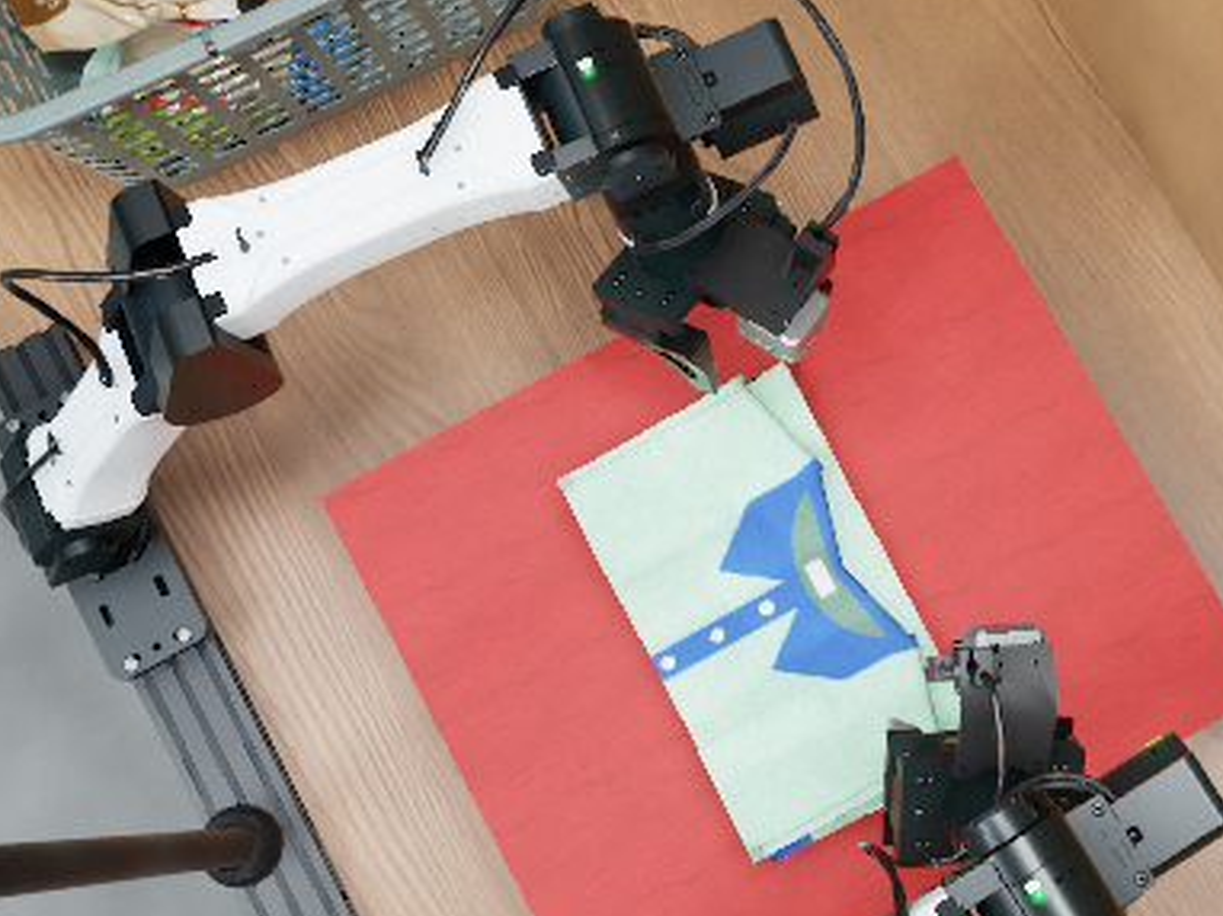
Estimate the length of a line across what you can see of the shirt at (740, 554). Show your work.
True size ≈ 28.3 cm
Opposite edges: (669, 416), (873, 810)
Apparent size = √((873 − 669)² + (810 − 416)²) = 444 px
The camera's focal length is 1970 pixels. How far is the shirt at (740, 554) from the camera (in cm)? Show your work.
Depth = focal length × true size ÷ apparent size = 1970 × 28.3 ÷ 444 = 125.6 cm
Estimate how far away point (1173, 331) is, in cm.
141.3
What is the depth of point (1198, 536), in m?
1.384
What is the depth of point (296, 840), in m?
1.320
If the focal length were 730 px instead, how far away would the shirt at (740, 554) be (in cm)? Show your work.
Depth = focal length × true size ÷ apparent size = 730 × 28.3 ÷ 444 = 46.5 cm
